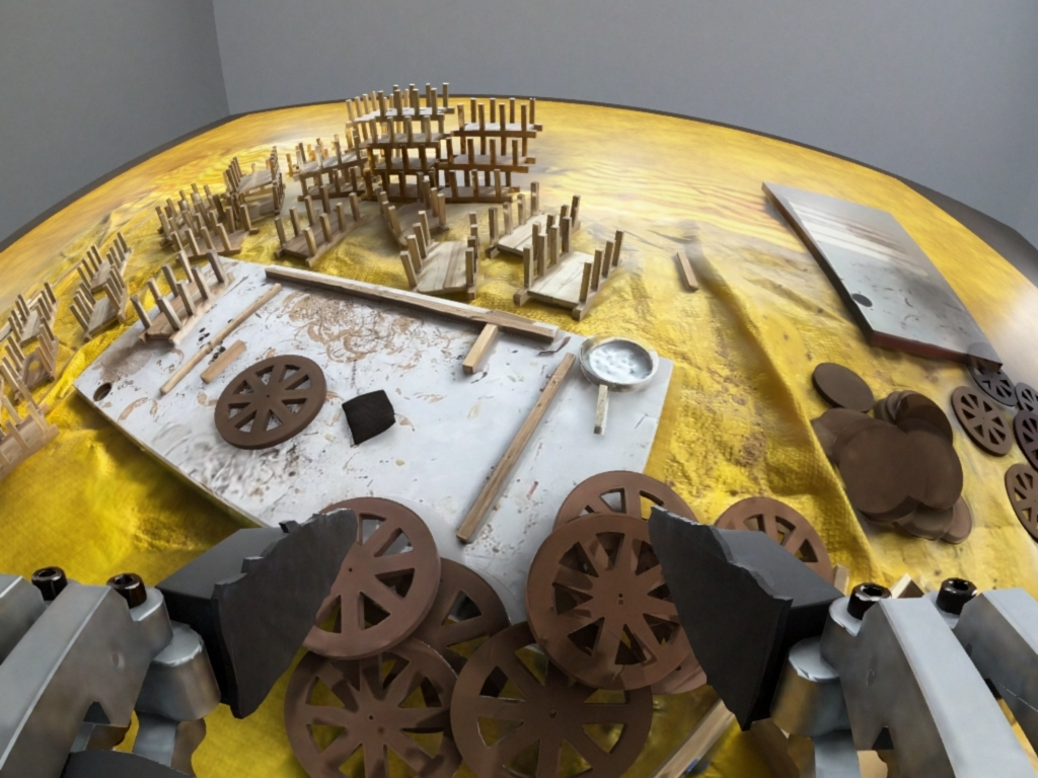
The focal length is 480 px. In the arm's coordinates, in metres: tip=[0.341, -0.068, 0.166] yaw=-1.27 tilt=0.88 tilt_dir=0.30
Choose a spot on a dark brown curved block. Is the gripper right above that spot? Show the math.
Dark brown curved block: at (361, 421)
Where the gripper would land: (510, 695)
Offset right in the picture ≈ -0.140 m
Offset up in the picture ≈ 0.227 m
Picture right, in the arm's axes = (cos(yaw), sin(yaw)) = (cos(-1.27), sin(-1.27)) = (0.296, -0.955)
Picture up, in the arm's axes = (-sin(yaw), cos(yaw)) = (0.955, 0.296)
Move = offset right * picture right + offset up * picture up = -0.140 * (0.296, -0.955) + 0.227 * (0.955, 0.296) = (0.175, 0.201) m
New position = tip + move = (0.341, -0.068) + (0.175, 0.201) = (0.516, 0.133) m
Distance to move = sqrt(0.175^2 + 0.201^2) = 0.267 m
Lined up (within 0.02 m)? 0.267 >= 0.02, so no
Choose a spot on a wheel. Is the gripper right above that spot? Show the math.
Wheel: at (573, 698)
Where the gripper would land: (510, 695)
Offset right in the picture ≈ 0.039 m
Offset up in the picture ≈ -0.008 m
Picture right, in the arm's axes = (cos(yaw), sin(yaw)) = (cos(-1.27), sin(-1.27)) = (0.296, -0.955)
Picture up, in the arm's axes = (-sin(yaw), cos(yaw)) = (0.955, 0.296)
Move = offset right * picture right + offset up * picture up = 0.039 * (0.296, -0.955) + (-0.008) * (0.955, 0.296) = (0.004, -0.040) m
New position = tip + move = (0.341, -0.068) + (0.004, -0.040) = (0.345, -0.108) m
Distance to move = sqrt(0.004^2 + (-0.040)^2) = 0.040 m
Lined up (within 0.02 m)? 0.040 >= 0.02, so no
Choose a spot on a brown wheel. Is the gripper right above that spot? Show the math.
Brown wheel: at (370, 672)
Where the gripper would land: (510, 695)
Offset right in the picture ≈ -0.092 m
Offset up in the picture ≈ 0.006 m
Picture right, in the arm's axes = (cos(yaw), sin(yaw)) = (cos(-1.27), sin(-1.27)) = (0.296, -0.955)
Picture up, in the arm's axes = (-sin(yaw), cos(yaw)) = (0.955, 0.296)
Move = offset right * picture right + offset up * picture up = -0.092 * (0.296, -0.955) + 0.006 * (0.955, 0.296) = (-0.022, 0.090) m
New position = tip + move = (0.341, -0.068) + (-0.022, 0.090) = (0.319, 0.022) m
Distance to move = sqrt((-0.022)^2 + 0.090^2) = 0.093 m
Lined up (within 0.02 m)? 0.093 >= 0.02, so no
